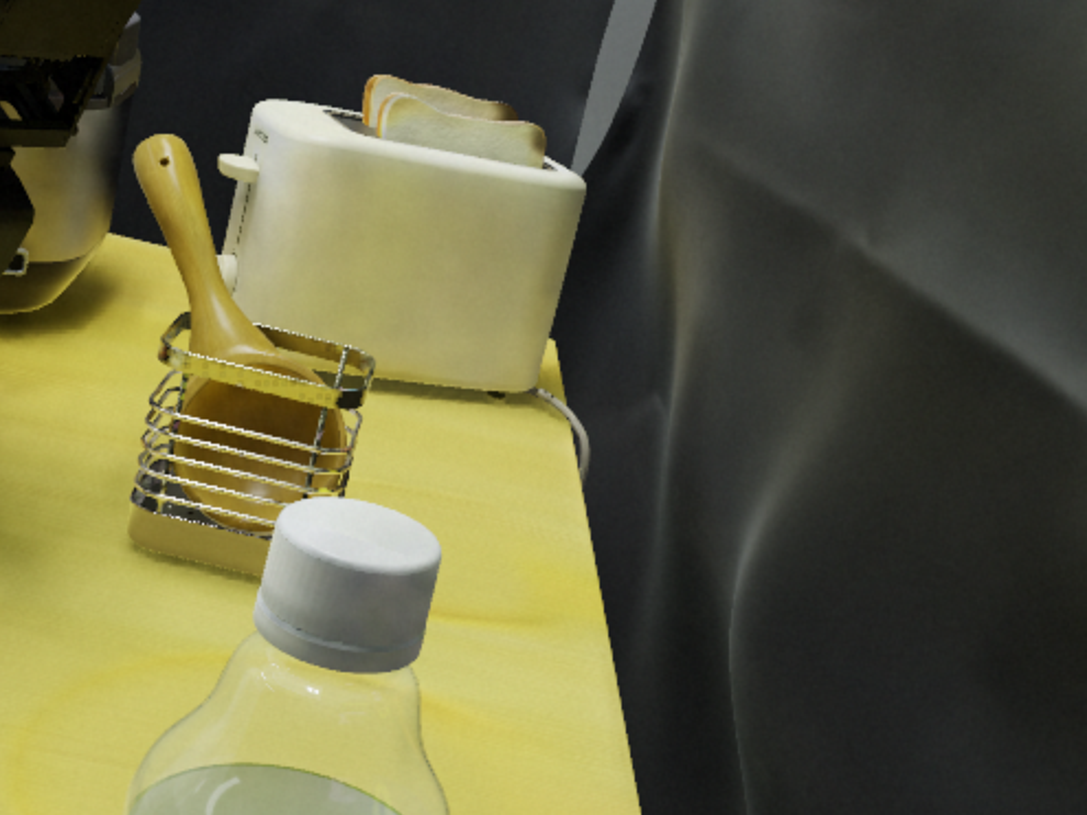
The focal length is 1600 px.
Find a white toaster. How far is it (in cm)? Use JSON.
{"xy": [319, 183], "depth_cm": 102.8}
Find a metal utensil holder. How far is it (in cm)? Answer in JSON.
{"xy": [154, 519], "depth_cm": 75.6}
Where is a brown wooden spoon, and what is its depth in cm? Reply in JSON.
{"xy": [170, 174], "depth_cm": 78.7}
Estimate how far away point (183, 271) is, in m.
0.786
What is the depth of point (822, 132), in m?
1.075
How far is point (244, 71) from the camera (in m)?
1.734
